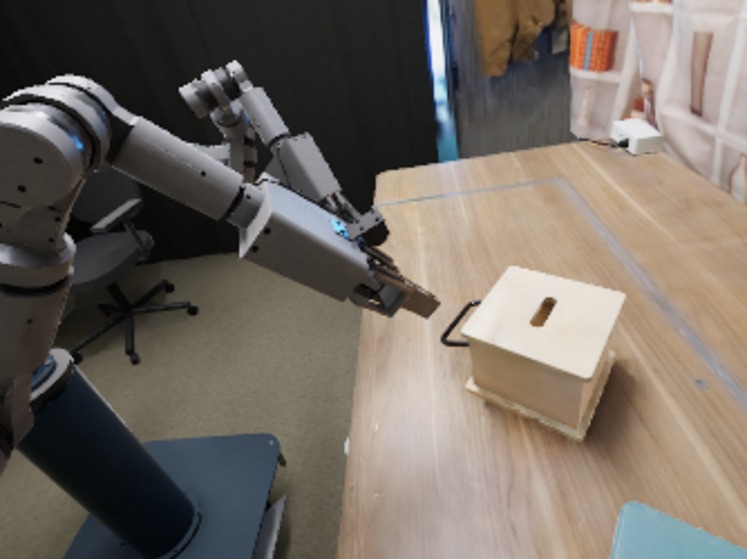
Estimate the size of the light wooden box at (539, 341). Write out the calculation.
True size ≈ 18.1 cm
Endpoints: (511, 411), (564, 279)
Size in pixels = √((564 - 511)² + (411 - 279)²) = 142 px
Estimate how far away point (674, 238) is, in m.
0.760
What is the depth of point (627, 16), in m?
1.098
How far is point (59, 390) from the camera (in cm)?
79.4
